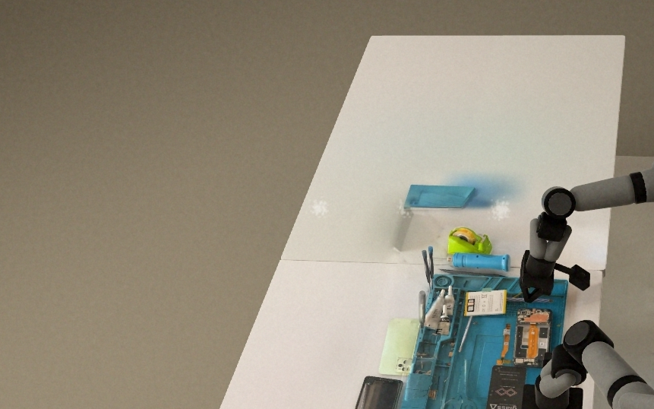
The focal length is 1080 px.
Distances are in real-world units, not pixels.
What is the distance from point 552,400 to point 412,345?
542 millimetres

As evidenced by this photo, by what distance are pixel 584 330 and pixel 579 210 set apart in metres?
0.519

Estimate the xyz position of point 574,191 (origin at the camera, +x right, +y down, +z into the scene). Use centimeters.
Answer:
(50.6, -2.7, 221.6)

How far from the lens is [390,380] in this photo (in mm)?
2270

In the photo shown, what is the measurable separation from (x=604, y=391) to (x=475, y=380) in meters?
0.616

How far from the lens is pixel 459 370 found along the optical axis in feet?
7.438

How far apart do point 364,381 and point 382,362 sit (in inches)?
2.60

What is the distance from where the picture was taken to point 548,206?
2.211 m

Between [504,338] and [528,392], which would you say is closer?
[528,392]

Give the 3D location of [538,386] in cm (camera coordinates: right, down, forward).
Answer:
(36.2, 31.1, 185.1)

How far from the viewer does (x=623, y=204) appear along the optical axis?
2.209 m

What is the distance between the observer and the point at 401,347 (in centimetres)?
234.3

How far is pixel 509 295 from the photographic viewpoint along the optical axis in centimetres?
241.0

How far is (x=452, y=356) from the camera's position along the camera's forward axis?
229.5 cm

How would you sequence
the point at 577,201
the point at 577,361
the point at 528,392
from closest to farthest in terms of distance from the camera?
the point at 577,361 → the point at 528,392 → the point at 577,201

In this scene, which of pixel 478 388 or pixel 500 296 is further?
pixel 500 296

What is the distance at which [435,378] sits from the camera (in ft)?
7.415
